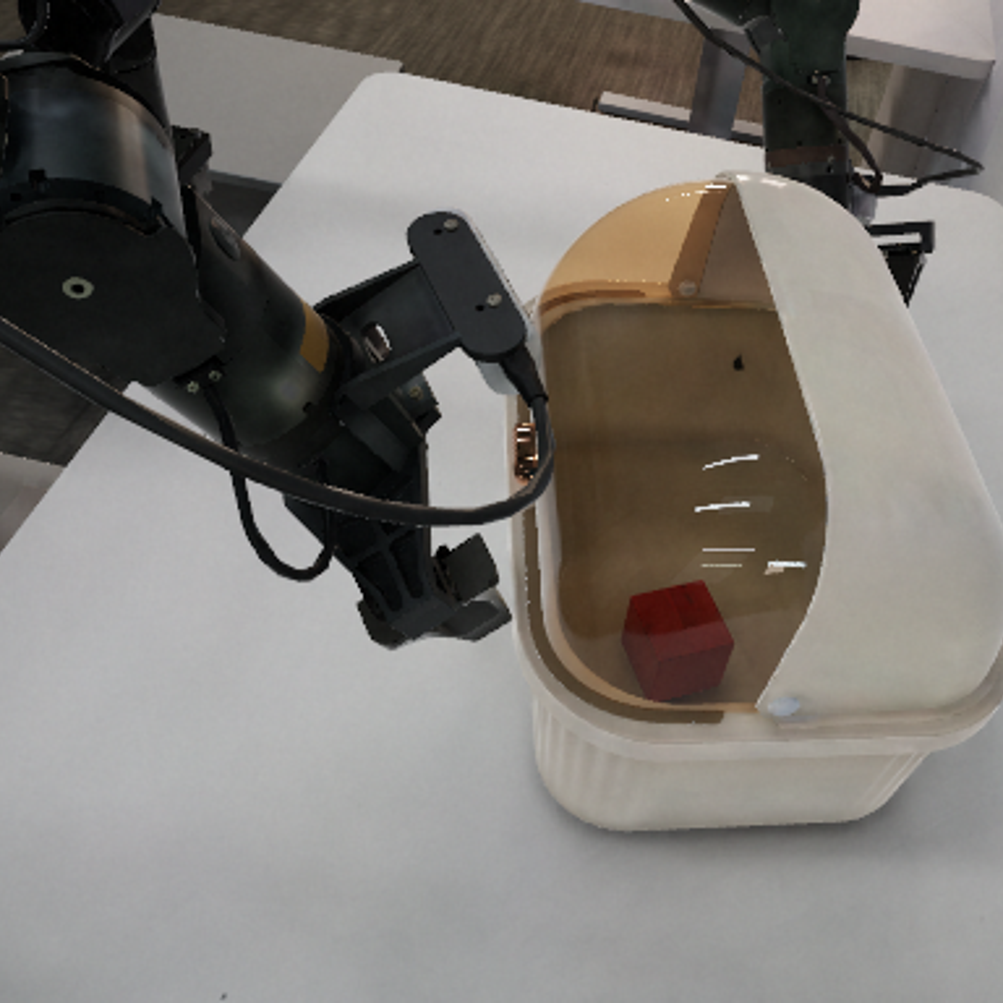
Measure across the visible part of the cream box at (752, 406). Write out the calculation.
Actual span ~ 36.0 cm
Opposite edges: (741, 170), (772, 825)
Apparent span = sqrt((772 - 741)**2 + (825 - 170)**2) = 656 px
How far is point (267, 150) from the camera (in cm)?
150.3
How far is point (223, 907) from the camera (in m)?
0.537
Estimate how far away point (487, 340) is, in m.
0.366
